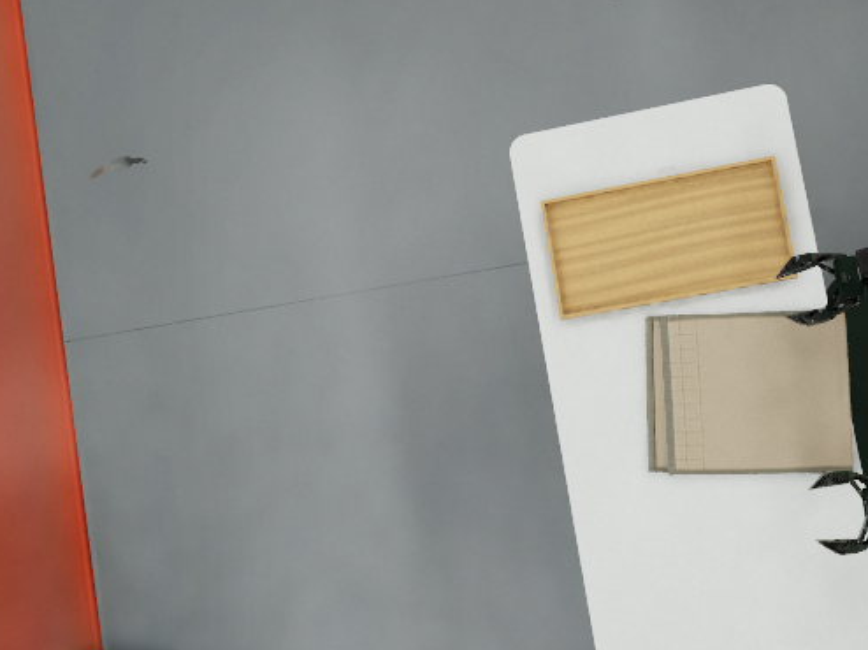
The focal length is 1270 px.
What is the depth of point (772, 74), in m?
3.476
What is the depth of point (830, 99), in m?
3.443
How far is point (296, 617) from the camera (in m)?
3.584
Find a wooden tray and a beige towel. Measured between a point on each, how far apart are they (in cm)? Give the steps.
Wooden tray: at (659, 248), depth ≈ 269.1 cm
Beige towel: at (775, 422), depth ≈ 261.8 cm
Gap in the image plane ≈ 42.9 cm
Depth gap = 269.1 − 261.8 = 7.3 cm
Distance = √(gap in the image plane² + depth gap²) = √(42.9² + 7.3²) = 43.5 cm
